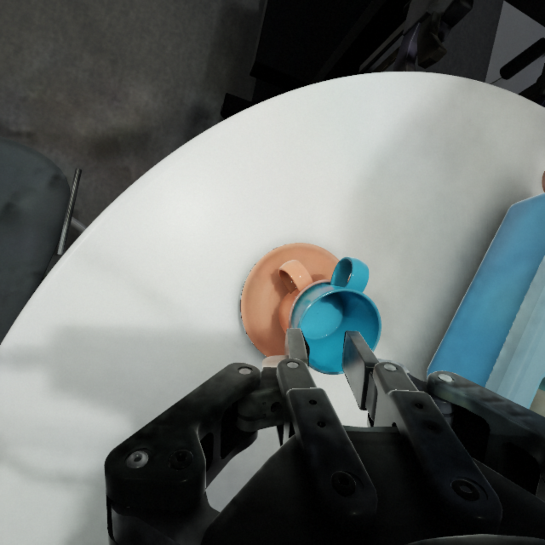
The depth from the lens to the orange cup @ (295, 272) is 228 millimetres.
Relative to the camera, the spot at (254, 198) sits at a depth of 266 millimetres.
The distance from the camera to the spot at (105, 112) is 1196 millimetres.
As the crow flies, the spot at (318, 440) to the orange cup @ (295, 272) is 154 millimetres.
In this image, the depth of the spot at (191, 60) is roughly 1287 millimetres.
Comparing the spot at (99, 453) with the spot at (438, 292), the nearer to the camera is the spot at (99, 453).
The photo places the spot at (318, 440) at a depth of 79 millimetres.
